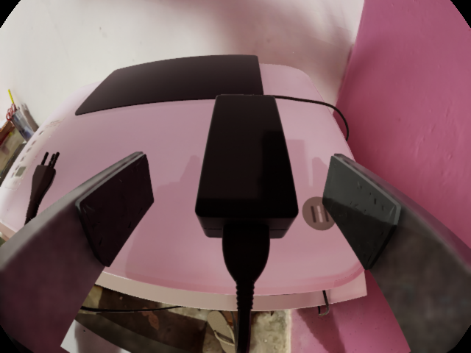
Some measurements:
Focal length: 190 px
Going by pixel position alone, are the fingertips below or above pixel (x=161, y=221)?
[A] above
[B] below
[A] above
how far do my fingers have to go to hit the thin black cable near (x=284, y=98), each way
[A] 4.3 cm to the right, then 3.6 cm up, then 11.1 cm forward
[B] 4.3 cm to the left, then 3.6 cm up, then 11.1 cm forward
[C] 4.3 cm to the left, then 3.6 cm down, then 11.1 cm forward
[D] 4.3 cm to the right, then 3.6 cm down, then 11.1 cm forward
[A] 4.3 cm to the right, then 3.6 cm up, then 11.1 cm forward
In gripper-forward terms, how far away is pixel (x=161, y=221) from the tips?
1.1 cm
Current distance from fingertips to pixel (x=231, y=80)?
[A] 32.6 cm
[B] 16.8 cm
[B] 16.8 cm
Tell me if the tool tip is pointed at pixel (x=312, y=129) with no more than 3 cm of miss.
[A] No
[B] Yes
[A] No
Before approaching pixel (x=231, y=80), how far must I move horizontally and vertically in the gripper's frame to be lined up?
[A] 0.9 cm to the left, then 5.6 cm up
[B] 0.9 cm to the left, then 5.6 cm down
[A] 0.9 cm to the left, then 5.6 cm up
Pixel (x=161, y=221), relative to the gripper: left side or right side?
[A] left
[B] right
[A] left
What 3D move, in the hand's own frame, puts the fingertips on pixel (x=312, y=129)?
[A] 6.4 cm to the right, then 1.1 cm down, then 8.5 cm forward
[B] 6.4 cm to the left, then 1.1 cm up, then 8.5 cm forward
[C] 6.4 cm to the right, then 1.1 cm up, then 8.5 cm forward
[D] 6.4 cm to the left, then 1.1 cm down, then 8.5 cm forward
[C] 6.4 cm to the right, then 1.1 cm up, then 8.5 cm forward
